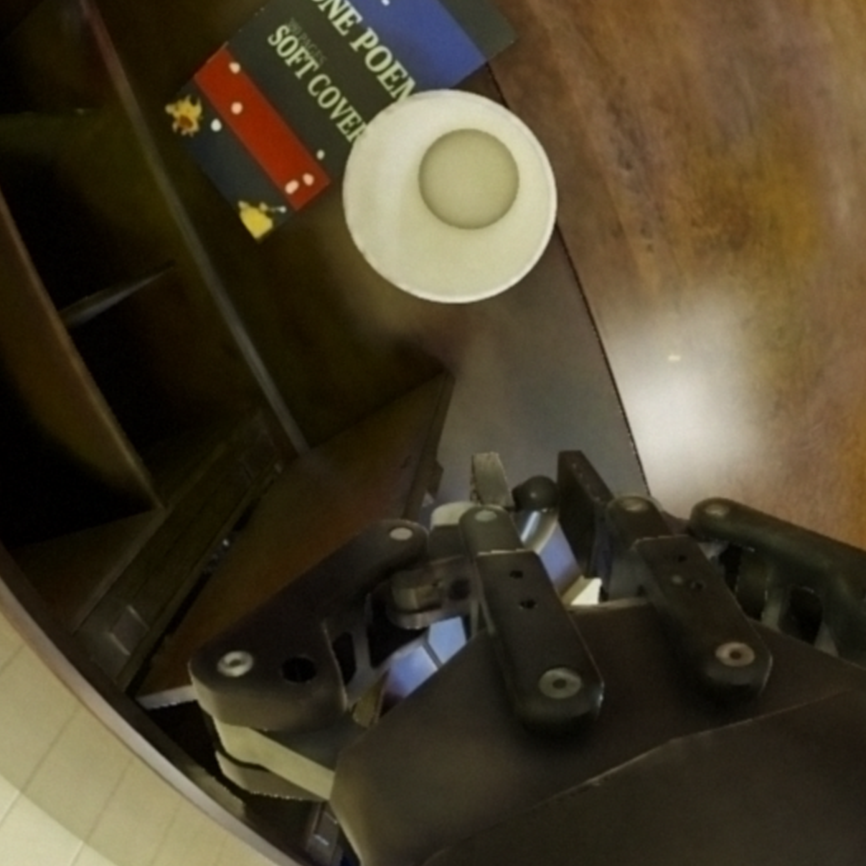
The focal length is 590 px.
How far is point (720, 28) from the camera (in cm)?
29.5
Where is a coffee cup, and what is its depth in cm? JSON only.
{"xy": [434, 200], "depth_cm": 34.0}
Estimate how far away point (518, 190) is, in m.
0.328
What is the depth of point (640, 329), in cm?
36.1
